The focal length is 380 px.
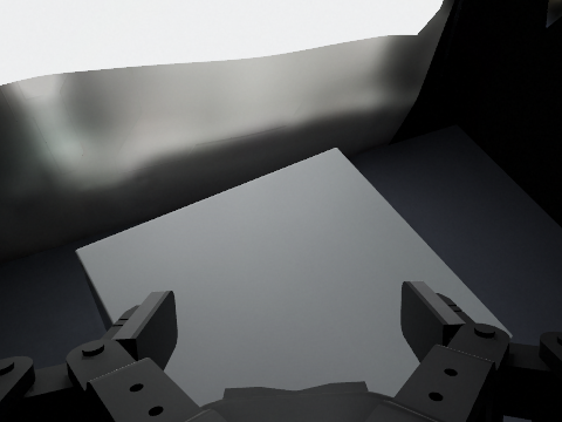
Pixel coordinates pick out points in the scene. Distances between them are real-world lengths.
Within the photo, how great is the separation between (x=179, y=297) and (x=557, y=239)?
0.812 metres

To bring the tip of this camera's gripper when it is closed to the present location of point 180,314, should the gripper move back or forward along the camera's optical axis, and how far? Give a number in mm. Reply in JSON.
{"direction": "forward", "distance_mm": 103}

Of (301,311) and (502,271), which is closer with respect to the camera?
(301,311)

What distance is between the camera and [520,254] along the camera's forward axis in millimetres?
707

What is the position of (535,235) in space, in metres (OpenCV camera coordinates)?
(0.521, 0.049, 0.750)

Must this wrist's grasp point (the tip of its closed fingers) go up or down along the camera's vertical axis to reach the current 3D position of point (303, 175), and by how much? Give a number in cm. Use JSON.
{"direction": "up", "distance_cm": 6.9}

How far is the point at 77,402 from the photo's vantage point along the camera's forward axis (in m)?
0.094

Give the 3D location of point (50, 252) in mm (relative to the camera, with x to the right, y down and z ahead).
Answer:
(-300, 55, 514)

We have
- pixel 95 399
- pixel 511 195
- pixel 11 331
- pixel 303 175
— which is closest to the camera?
pixel 95 399

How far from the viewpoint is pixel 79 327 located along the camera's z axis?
0.468 m

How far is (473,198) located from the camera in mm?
772

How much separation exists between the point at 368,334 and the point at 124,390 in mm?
227

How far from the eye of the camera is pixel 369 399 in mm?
77

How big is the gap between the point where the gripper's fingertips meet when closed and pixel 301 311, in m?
0.128

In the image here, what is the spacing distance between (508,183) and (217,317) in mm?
809

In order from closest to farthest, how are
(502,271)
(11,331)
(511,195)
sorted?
(11,331) → (502,271) → (511,195)

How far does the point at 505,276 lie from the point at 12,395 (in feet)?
2.457

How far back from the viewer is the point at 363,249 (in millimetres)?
317

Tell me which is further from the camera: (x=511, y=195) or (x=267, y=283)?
(x=511, y=195)

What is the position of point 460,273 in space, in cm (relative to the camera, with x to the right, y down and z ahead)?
(31.4, 10.9, 64.8)

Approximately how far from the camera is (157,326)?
0.123m

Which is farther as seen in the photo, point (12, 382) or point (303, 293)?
point (303, 293)

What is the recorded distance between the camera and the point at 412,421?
5.9 cm

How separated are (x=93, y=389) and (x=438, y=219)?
72.1 cm

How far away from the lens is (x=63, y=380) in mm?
95

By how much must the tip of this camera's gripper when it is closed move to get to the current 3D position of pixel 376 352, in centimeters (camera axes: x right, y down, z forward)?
(6.4, 6.4, 11.7)

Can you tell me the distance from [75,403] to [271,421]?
52 mm
